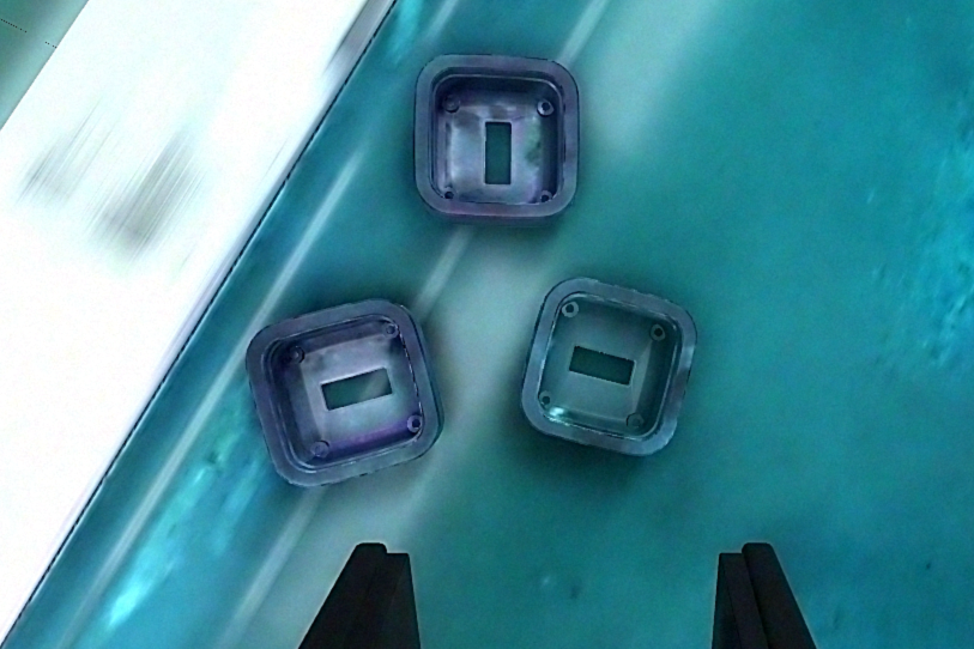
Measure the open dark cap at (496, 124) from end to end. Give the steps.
True size: about 3.2 cm
Edges: (496, 55), (496, 226)
Size in pixels = 226 - 55 = 171 px
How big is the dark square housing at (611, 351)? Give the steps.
True size: about 3.1 cm
Edges: (588, 445), (627, 287)
Size in pixels = sqrt((627 - 588)^2 + (445 - 287)^2) = 163 px
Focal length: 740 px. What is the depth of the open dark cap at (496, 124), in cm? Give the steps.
Distance from the camera = focal length * true size / size in pixels = 740 * 3.2 / 171 = 13.8 cm
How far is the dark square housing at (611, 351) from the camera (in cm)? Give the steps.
Distance from the camera = focal length * true size / size in pixels = 740 * 3.1 / 163 = 14.1 cm
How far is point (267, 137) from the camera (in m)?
0.15
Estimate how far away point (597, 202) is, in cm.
15.8
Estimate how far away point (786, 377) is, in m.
0.16
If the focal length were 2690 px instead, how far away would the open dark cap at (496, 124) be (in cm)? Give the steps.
Distance from the camera = focal length * true size / size in pixels = 2690 * 3.2 / 171 = 50.3 cm
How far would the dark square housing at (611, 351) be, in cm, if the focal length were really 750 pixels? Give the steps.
Distance from the camera = focal length * true size / size in pixels = 750 * 3.1 / 163 = 14.3 cm
